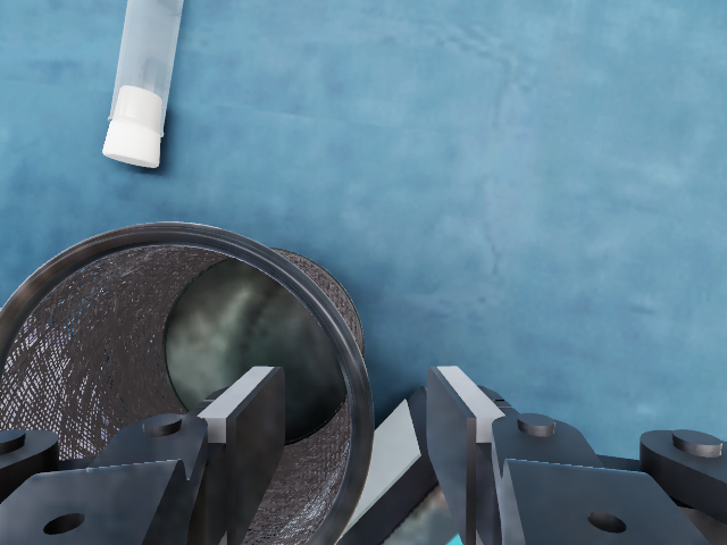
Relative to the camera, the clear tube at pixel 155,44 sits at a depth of 158 millimetres.
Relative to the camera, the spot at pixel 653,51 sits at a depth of 173 millimetres.
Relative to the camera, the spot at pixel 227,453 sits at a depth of 67 millimetres.
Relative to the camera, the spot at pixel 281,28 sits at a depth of 174 millimetres.
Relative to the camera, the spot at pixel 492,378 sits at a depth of 177 millimetres.
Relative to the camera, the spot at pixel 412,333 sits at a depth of 177 millimetres.
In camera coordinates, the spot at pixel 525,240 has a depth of 175 millimetres.
